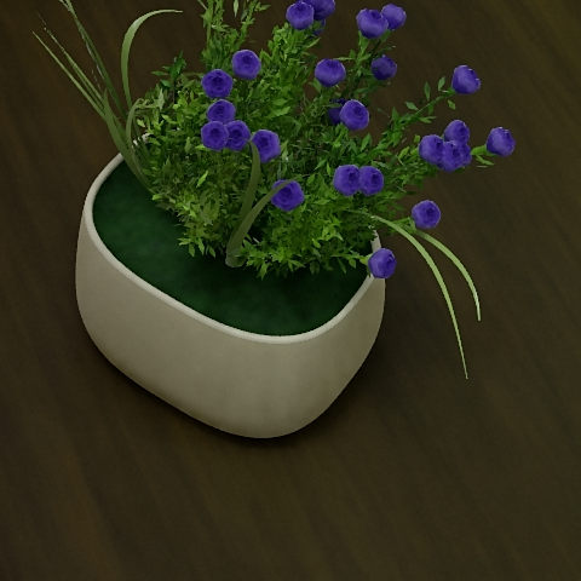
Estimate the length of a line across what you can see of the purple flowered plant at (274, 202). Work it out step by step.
True size: about 14.6 cm
Endpoints: (274, 28), (274, 436)
Size in the image = 436 - 28 = 408 px
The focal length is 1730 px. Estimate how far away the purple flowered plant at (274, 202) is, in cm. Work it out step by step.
Distance from the camera = focal length * true size / size in the image = 1730 * 14.6 / 408 = 61.9 cm
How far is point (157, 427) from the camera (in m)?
0.646
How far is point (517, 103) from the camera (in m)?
0.754
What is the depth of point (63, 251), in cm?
68.8
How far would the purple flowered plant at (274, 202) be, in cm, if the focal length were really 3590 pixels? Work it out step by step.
Distance from the camera = focal length * true size / size in the image = 3590 * 14.6 / 408 = 128.5 cm
